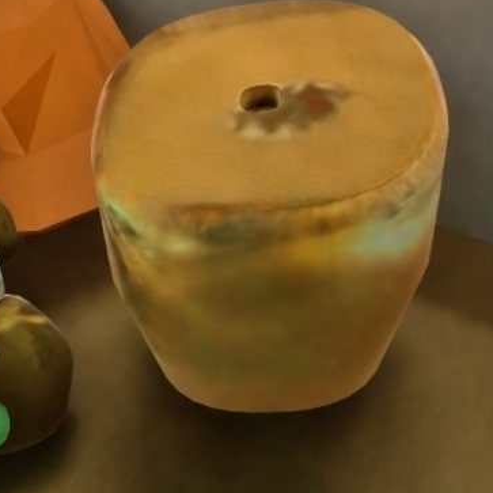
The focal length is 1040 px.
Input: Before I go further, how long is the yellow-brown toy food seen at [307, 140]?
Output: Maybe 7.2 cm.
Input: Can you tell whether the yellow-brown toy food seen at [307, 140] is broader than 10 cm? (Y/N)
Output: N.
